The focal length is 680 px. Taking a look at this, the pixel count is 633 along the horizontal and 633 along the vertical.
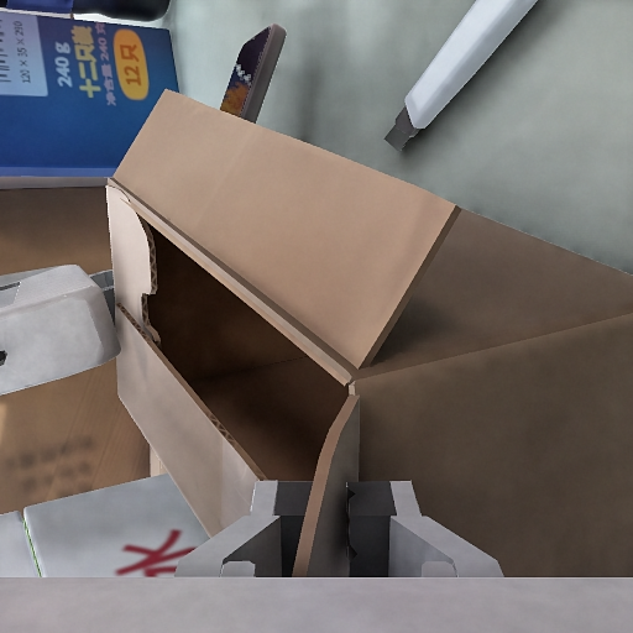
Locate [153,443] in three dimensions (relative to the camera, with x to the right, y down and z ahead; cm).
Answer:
(-7.1, 5.5, 29.9)

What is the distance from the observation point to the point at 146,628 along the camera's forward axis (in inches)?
3.68

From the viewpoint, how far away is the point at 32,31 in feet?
1.937

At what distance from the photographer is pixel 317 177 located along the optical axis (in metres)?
0.205

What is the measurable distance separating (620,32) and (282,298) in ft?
0.545

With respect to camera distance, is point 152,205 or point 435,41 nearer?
point 152,205

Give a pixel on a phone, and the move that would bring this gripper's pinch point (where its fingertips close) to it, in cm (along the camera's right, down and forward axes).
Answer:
[251, 87], offset (-4.0, -17.2, 22.4)

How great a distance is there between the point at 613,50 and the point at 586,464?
15.2cm

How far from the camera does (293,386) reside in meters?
0.365

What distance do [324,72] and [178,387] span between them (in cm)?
25.3

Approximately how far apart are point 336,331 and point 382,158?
233 millimetres

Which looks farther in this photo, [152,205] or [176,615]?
[152,205]

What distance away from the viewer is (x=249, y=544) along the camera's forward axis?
0.129m

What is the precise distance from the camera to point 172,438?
0.276 metres

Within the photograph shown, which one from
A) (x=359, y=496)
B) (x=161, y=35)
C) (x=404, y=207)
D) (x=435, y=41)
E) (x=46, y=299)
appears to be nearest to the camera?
(x=359, y=496)

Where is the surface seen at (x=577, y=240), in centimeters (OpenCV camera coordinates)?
(10.6, -3.1, 27.8)

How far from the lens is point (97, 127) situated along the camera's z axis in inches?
23.93

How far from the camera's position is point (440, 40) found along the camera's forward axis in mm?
334
